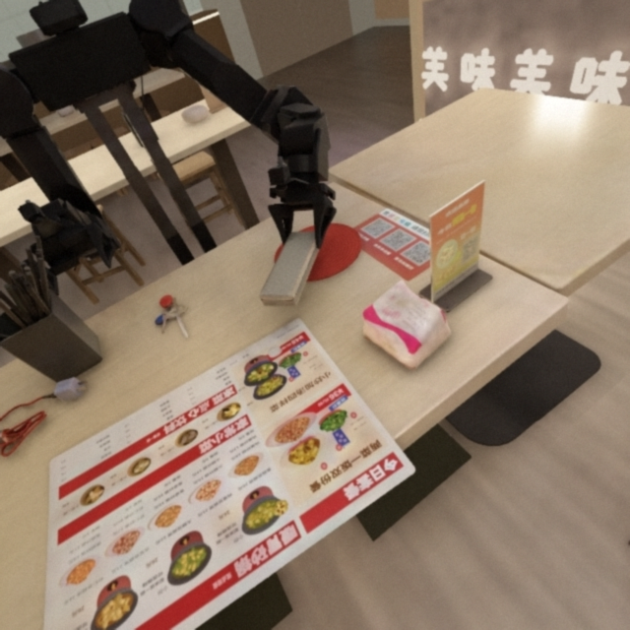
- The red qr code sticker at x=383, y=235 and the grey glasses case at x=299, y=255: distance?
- Approximately 194 mm.
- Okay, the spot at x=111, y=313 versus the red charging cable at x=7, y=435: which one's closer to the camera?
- The red charging cable at x=7, y=435.
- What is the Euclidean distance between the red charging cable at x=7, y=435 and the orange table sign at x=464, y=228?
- Approximately 755 mm.
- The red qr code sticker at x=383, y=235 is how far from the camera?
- Approximately 697 mm.
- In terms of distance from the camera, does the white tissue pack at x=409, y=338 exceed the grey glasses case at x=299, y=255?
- No.
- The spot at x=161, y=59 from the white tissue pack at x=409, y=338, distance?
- Approximately 939 mm.
